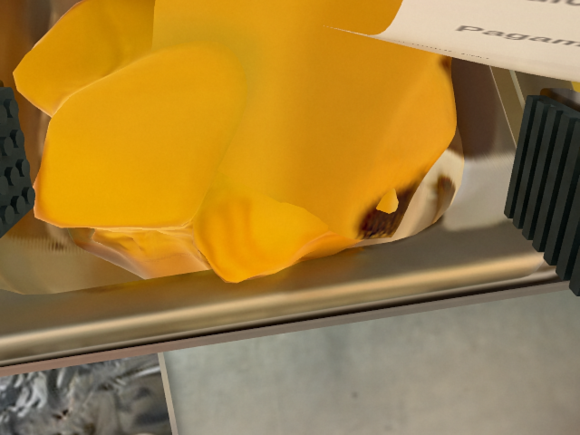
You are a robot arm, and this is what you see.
Length of the straight line joining the point at (223,238) and the point at (300,325) (centimetres)?
Answer: Roughly 3.5 cm.
How far does the point at (223,238) lie from the point of view of this shot (centimetres)?
Answer: Roughly 13.6 cm.
How much farther from the camera is the point at (300,325) than the point at (82,207) (centimetres)?
Answer: Roughly 2.6 cm.
